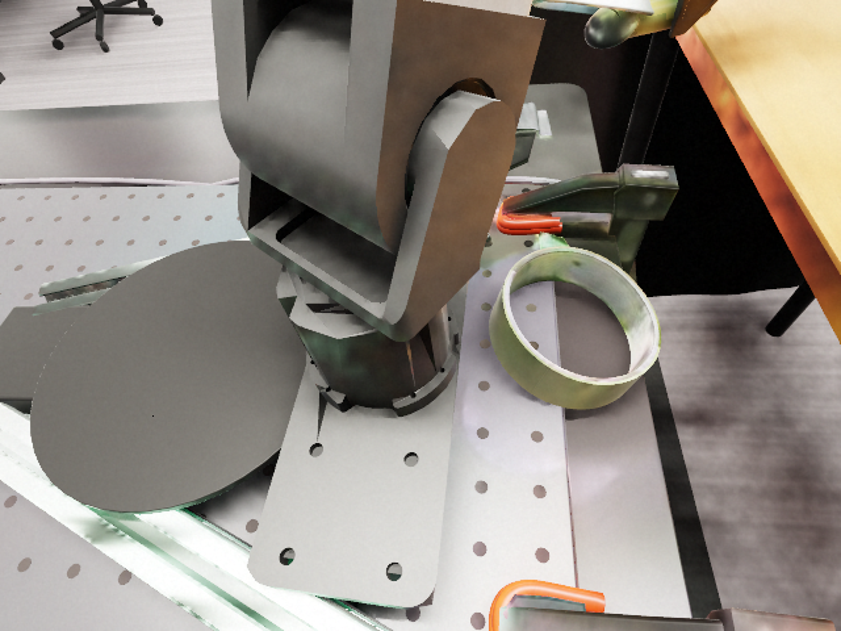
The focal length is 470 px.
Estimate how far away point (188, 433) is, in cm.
21.1
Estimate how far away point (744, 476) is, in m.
1.001
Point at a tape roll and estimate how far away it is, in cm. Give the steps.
Pixel: (543, 384)
Opposite edges: (507, 276), (637, 380)
Span in pixels = sqrt((637 - 507)^2 + (380 - 276)^2) = 166 px
Real span ≈ 7.8 cm
Depth = focal length * real span / span in pixels = 470 * 7.8 / 166 = 22.1 cm
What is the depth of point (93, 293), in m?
0.275
